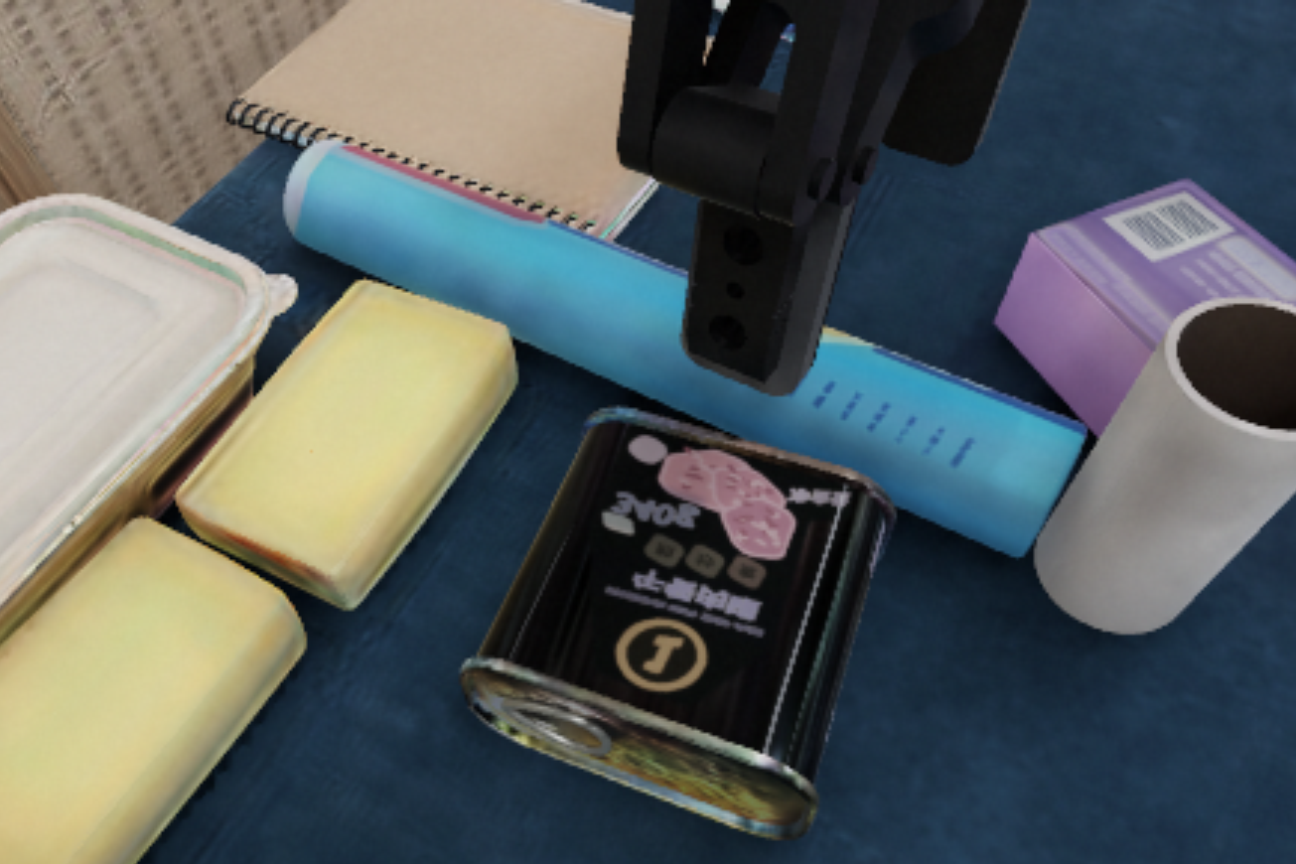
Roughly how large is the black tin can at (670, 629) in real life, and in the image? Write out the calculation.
True span ~ 10.4 cm
Endpoints: (626, 785), (726, 435)
Apparent span = sqrt((726 - 626)**2 + (785 - 435)**2) = 364 px
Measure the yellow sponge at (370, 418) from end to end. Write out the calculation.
True span ~ 11.1 cm
Endpoints: (253, 565), (458, 310)
Apparent span = sqrt((458 - 253)**2 + (565 - 310)**2) = 327 px
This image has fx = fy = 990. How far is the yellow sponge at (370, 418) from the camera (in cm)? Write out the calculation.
Distance = focal length * true span / apparent span = 990 * 11.1 / 327 = 33.6 cm
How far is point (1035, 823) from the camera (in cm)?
27.0
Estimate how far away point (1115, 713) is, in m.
0.286
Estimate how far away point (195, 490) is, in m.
0.315
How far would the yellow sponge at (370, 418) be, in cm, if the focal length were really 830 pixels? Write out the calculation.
Distance = focal length * true span / apparent span = 830 * 11.1 / 327 = 28.2 cm
